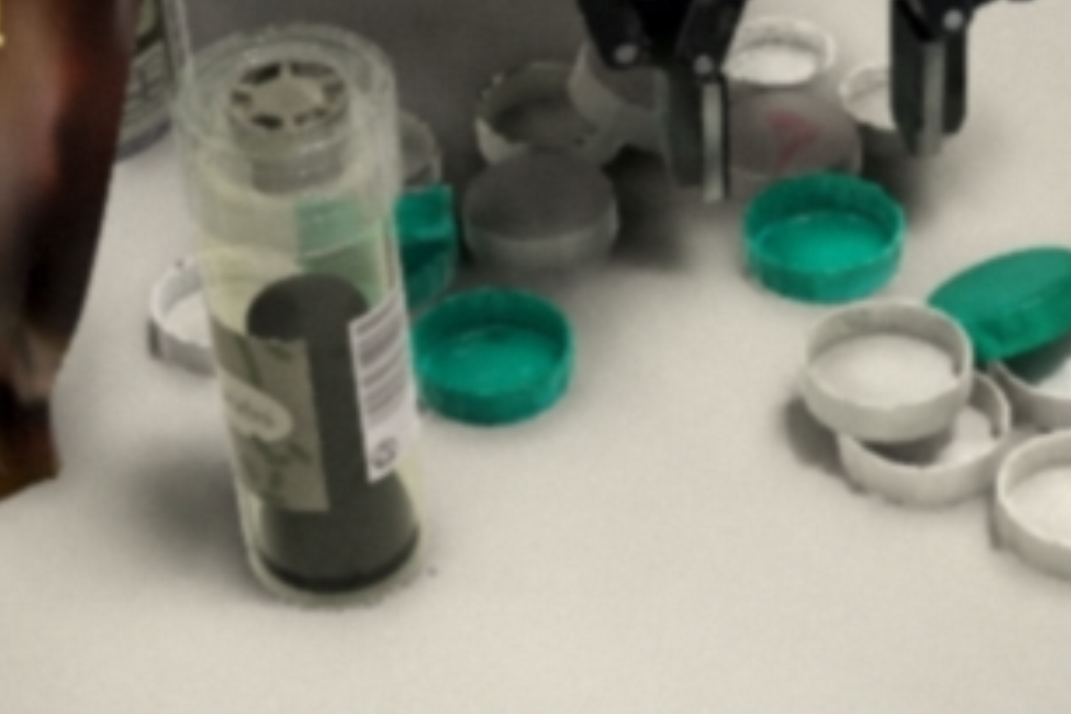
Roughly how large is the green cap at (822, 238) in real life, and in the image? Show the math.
True span ≈ 4.0 cm
Endpoints: (742, 238), (902, 238)
Apparent span = 902 - 742 = 160 px
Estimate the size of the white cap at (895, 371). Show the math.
True span ≈ 3.9 cm
Endpoints: (802, 371), (972, 371)
Apparent span = 972 - 802 = 170 px
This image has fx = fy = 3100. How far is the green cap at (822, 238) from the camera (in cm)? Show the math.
Depth = focal length · true span / apparent span = 3100 · 4.0 / 160 = 77.5 cm
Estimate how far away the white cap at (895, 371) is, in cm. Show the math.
Depth = focal length · true span / apparent span = 3100 · 3.9 / 170 = 71.1 cm
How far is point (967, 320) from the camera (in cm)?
73.4
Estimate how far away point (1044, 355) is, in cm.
75.2
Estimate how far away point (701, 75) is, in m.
0.74
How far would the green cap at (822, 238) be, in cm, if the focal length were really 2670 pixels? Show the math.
Depth = focal length · true span / apparent span = 2670 · 4.0 / 160 = 66.8 cm
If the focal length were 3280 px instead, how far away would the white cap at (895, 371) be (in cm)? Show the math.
Depth = focal length · true span / apparent span = 3280 · 3.9 / 170 = 75.2 cm
